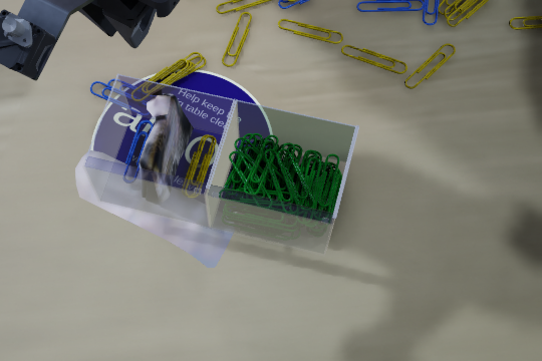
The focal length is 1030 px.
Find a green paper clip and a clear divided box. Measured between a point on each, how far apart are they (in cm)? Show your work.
Green paper clip: at (319, 194), depth ≈ 68.9 cm
Clear divided box: at (138, 102), depth ≈ 72.6 cm
Gap in the image plane ≈ 13.9 cm
Depth gap = 72.6 - 68.9 = 3.7 cm
Total distance = sqrt(gap in the image plane^2 + depth gap^2) = sqrt(13.9^2 + 3.7^2) = 14.4 cm
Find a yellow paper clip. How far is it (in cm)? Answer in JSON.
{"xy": [207, 165], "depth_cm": 71.7}
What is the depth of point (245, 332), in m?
0.67
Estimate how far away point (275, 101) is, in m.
0.74
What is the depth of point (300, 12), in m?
0.78
